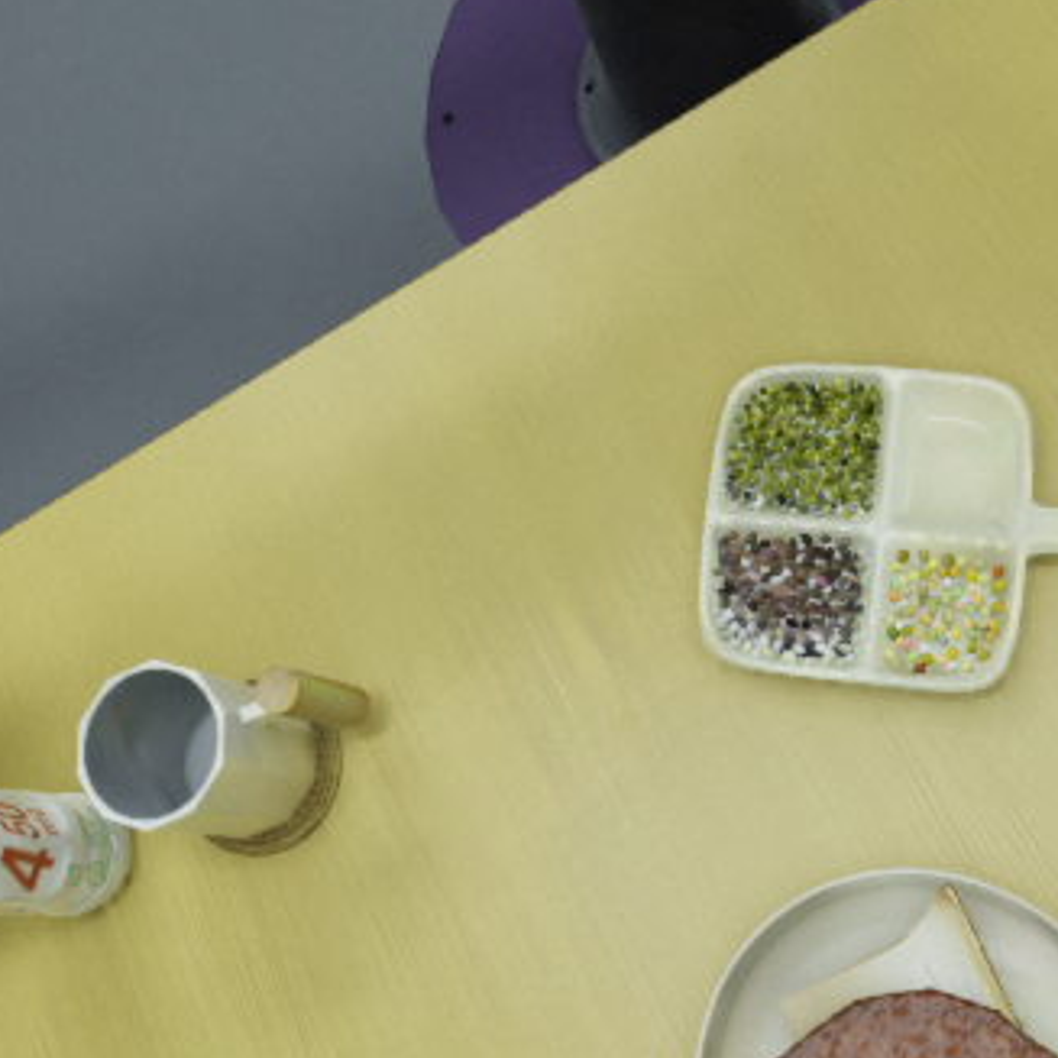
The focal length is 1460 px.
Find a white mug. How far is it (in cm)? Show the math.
Position in the image: (224, 755)
Opposite edges: (78, 743), (313, 754)
Size in pixels = sqrt((313 - 78)**2 + (754 - 743)**2) = 235 px
Physical size ~ 12.3 cm
Depth = focal length * physical size / size in pixels = 1460 * 12.3 / 235 = 76.4 cm
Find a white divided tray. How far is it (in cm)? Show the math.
Position in the image: (975, 422)
Opposite edges: (887, 685), (922, 369)
Size in pixels = sqrt((922 - 887)**2 + (685 - 369)**2) = 318 px
Physical size ~ 16.5 cm
Depth = focal length * physical size / size in pixels = 1460 * 16.5 / 318 = 75.8 cm
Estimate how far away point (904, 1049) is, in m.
0.659
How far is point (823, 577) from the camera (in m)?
0.746
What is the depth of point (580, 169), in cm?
133.6
